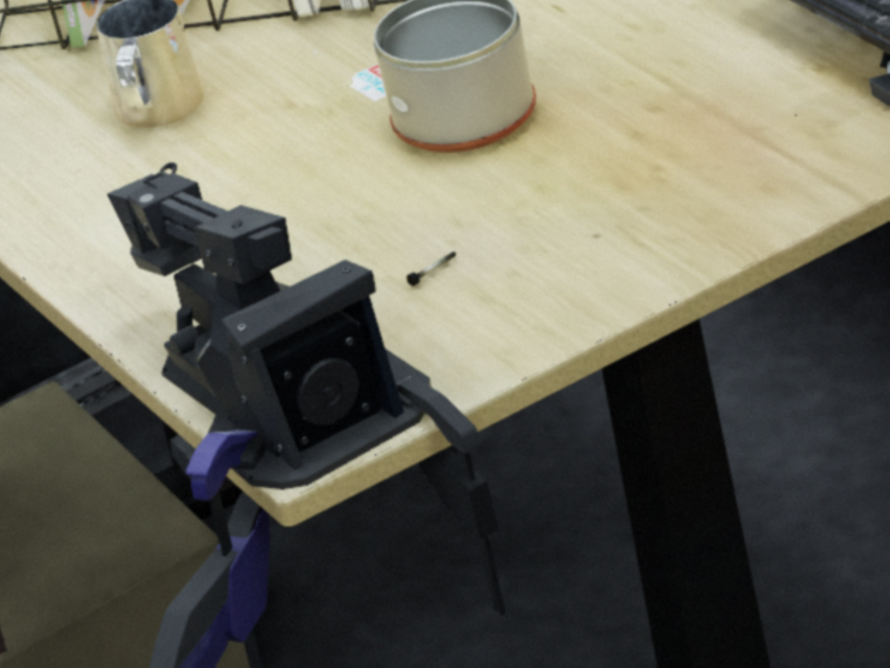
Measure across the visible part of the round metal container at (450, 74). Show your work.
Real size ≈ 11.3 cm
Edge pixels: (383, 85), (526, 55)
Size in pixels = √((526 - 383)² + (85 - 55)²) = 146 px
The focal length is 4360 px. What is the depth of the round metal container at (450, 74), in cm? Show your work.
Depth = focal length · real size / size in pixels = 4360 · 11.3 / 146 = 337.5 cm
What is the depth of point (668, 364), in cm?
330.6
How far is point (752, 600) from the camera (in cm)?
343.7
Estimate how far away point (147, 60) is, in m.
3.505
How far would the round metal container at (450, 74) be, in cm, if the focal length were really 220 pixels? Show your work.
Depth = focal length · real size / size in pixels = 220 · 11.3 / 146 = 17.0 cm
